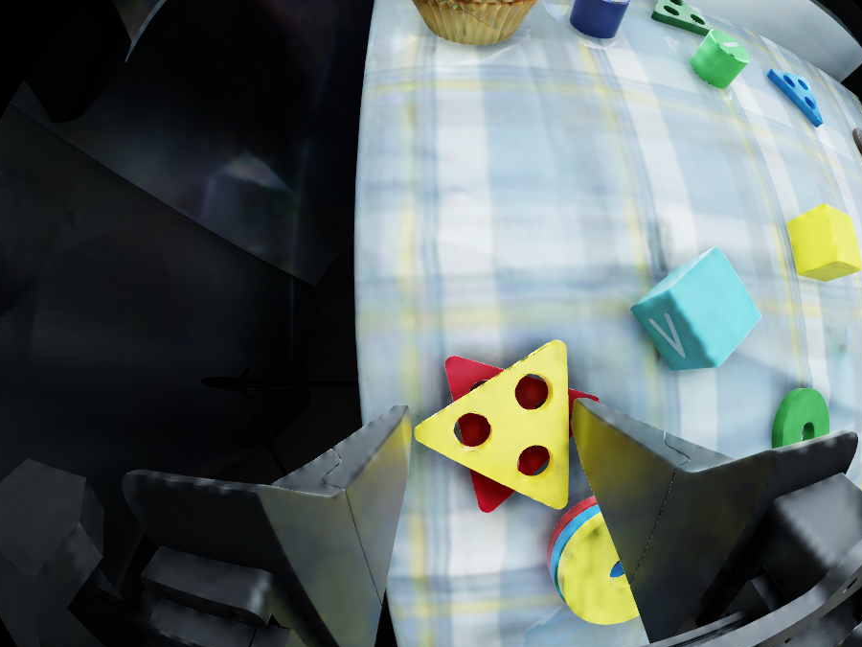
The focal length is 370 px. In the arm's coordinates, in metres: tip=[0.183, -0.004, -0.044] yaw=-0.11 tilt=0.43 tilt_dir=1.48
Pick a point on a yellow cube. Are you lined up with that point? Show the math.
Yellow cube: at (840, 254)
Where the gripper would land: (490, 417)
Offset right in the image: about 0.166 m
Offset up in the image: about 0.063 m
Image right, in the arm's axes = (cos(yaw), sin(yaw)) = (cos(-0.11), sin(-0.11)) = (0.994, -0.110)
Image up, in the arm's axes = (-sin(yaw), cos(yaw)) = (0.110, 0.994)
Move = offset right * image right + offset up * image up = 0.166 * (0.994, -0.110) + 0.063 * (0.110, 0.994) = (0.172, 0.044) m
Goal = tip + move = (0.183, -0.004) + (0.172, 0.044) = (0.355, 0.040) m
Distance to move = sqrt(0.172^2 + 0.044^2) = 0.178 m
Lined up (within 0.02 m)? 0.178 >= 0.02, so no
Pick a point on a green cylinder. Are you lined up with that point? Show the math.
Green cylinder: at (722, 59)
Where the gripper would land: (490, 417)
Offset right in the image: about 0.137 m
Offset up in the image: about 0.180 m
Image right, in the arm's axes = (cos(yaw), sin(yaw)) = (cos(-0.11), sin(-0.11)) = (0.994, -0.110)
Image up, in the arm's axes = (-sin(yaw), cos(yaw)) = (0.110, 0.994)
Move = offset right * image right + offset up * image up = 0.137 * (0.994, -0.110) + 0.180 * (0.110, 0.994) = (0.156, 0.164) m
Goal = tip + move = (0.183, -0.004) + (0.156, 0.164) = (0.339, 0.160) m
Distance to move = sqrt(0.156^2 + 0.164^2) = 0.226 m
Lined up (within 0.02 m)? 0.226 >= 0.02, so no
